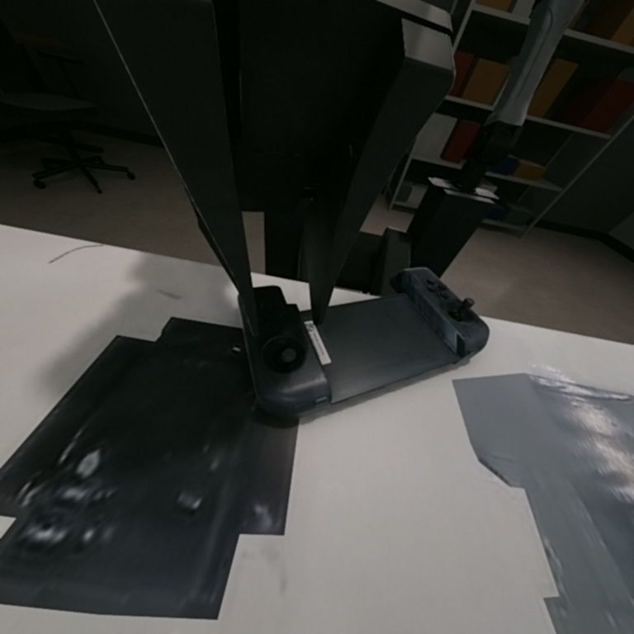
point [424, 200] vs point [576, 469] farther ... point [424, 200]
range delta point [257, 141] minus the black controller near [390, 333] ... -10.8 cm
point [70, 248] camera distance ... 22.2 cm
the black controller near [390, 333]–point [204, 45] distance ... 19.1 cm
